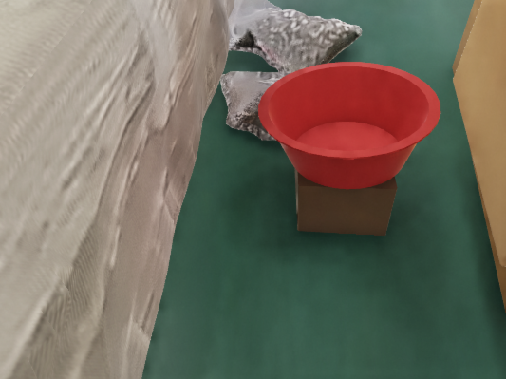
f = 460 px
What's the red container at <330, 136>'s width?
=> ~144mm
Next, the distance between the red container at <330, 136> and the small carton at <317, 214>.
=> ~81mm
